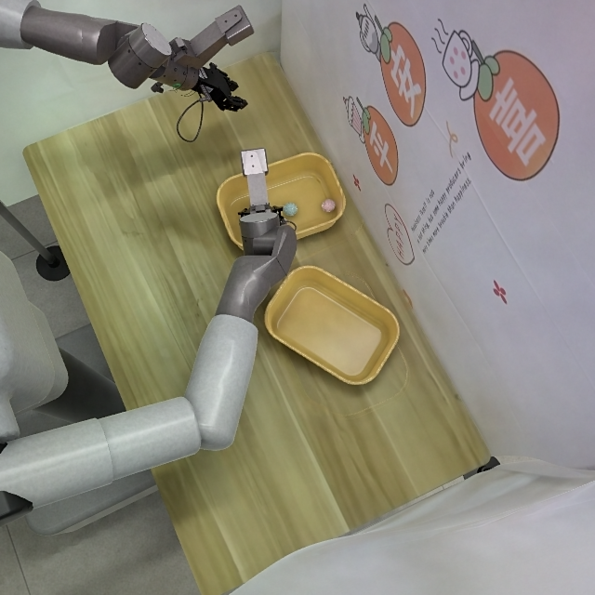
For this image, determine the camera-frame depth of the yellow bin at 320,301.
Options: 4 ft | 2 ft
4 ft

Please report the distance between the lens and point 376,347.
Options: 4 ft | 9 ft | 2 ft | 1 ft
4 ft

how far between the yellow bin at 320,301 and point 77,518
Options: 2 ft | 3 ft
3 ft

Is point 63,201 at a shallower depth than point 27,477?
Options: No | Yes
No

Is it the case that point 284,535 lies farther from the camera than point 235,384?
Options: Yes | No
Yes

